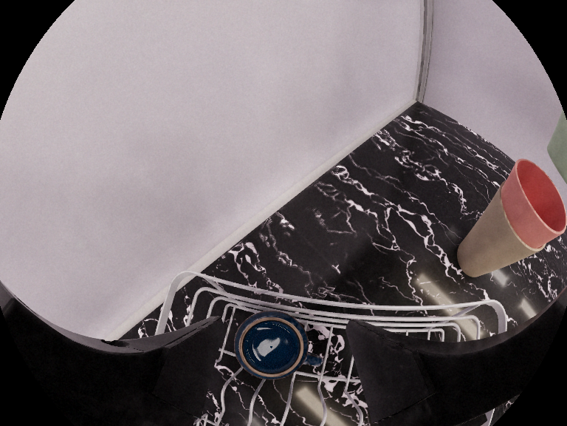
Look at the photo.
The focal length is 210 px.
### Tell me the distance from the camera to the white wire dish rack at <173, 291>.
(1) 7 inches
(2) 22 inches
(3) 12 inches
(1) 7 inches

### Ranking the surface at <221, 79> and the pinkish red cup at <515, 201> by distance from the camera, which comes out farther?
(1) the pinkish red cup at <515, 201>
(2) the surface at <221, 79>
(2) the surface at <221, 79>

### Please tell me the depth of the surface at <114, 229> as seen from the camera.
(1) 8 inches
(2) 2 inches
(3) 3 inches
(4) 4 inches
(1) 8 inches

